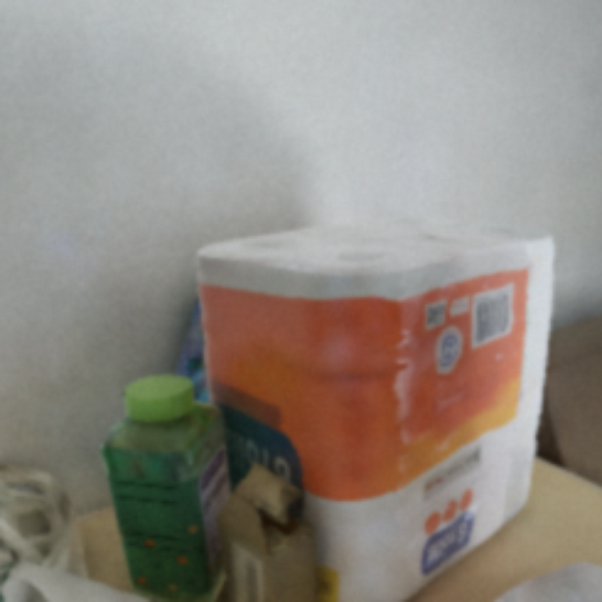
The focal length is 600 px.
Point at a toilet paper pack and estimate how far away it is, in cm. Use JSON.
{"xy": [298, 332], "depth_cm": 41.8}
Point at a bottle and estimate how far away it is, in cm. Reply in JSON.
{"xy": [165, 539], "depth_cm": 48.7}
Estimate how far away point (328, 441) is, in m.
0.431
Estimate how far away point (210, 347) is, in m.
0.518
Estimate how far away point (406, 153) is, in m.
0.759
